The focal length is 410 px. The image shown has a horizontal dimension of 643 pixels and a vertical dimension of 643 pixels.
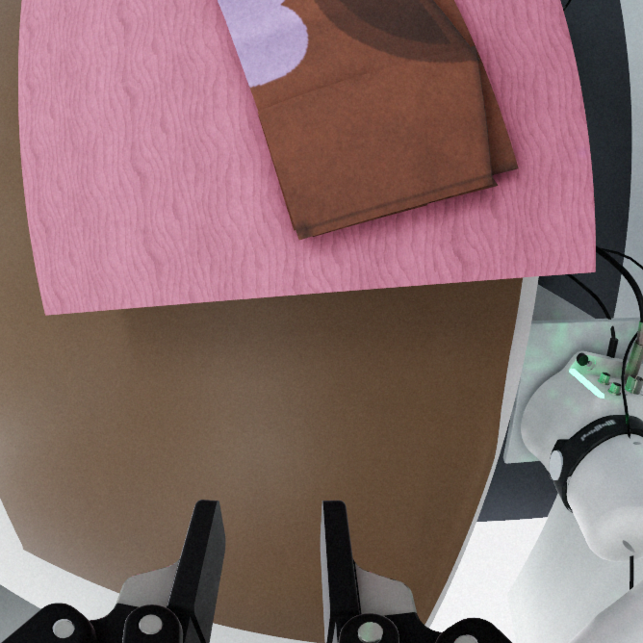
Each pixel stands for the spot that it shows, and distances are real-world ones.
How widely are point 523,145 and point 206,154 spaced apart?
211 mm

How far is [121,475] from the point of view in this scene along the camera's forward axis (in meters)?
0.485

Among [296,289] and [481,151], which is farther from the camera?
[296,289]

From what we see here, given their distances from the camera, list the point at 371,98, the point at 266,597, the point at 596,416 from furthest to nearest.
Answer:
the point at 266,597 → the point at 596,416 → the point at 371,98

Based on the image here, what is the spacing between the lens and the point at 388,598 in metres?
0.076

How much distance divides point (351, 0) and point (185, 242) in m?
0.199

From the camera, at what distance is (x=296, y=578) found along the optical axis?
0.499 m

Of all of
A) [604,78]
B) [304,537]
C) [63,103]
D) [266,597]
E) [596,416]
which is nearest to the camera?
[63,103]

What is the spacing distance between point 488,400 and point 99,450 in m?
0.484

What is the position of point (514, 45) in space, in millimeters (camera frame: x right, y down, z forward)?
(130, -178, 205)

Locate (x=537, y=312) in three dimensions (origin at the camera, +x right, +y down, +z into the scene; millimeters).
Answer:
(368, -12, 629)

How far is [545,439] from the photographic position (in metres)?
0.429

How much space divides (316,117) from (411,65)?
0.067 meters

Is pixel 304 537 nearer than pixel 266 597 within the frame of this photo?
Yes

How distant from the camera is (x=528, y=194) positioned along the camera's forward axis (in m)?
0.234

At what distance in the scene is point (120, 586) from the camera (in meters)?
0.583

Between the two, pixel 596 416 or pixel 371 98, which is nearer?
pixel 371 98

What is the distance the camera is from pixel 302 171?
0.762 feet

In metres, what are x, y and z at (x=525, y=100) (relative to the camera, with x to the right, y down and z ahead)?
(0.135, -0.140, 0.216)

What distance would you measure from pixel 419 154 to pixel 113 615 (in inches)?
9.70

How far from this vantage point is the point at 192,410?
434mm

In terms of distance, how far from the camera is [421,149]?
0.219 m

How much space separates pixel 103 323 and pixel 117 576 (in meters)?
0.497
